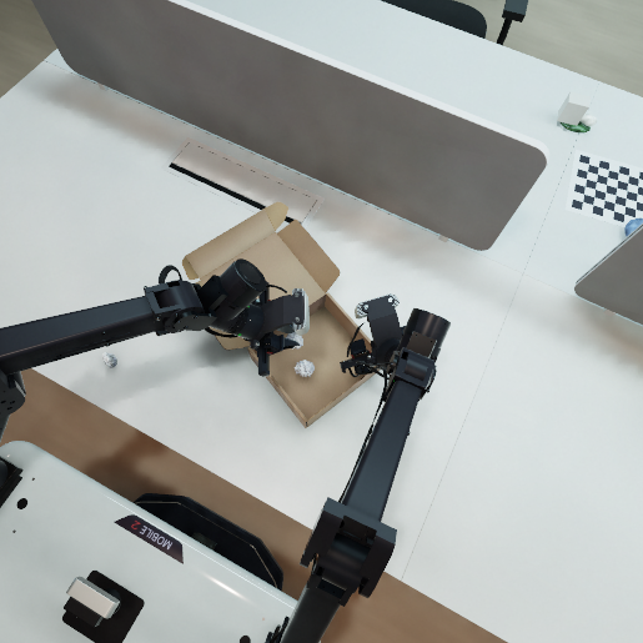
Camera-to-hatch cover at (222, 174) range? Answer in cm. 115.0
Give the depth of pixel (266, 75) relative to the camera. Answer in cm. 92.4
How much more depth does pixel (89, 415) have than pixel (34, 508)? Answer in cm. 80.4
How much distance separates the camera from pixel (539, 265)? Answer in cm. 107.6
